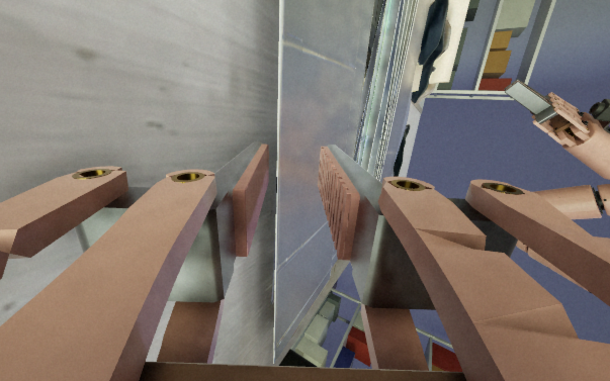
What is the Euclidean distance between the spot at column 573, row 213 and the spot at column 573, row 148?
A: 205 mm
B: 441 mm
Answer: A: 205 mm
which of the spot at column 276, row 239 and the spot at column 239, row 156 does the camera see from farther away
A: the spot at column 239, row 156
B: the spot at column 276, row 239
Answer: B: the spot at column 276, row 239
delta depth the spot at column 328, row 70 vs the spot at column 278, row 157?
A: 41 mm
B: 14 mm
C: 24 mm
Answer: C: 24 mm
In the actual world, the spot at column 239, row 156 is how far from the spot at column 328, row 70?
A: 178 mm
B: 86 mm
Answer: B: 86 mm
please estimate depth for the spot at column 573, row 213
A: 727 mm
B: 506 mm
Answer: B: 506 mm
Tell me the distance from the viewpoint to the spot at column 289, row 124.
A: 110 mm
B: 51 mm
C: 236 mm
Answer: A: 110 mm
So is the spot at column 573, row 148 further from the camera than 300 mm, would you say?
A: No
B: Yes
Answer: B: Yes
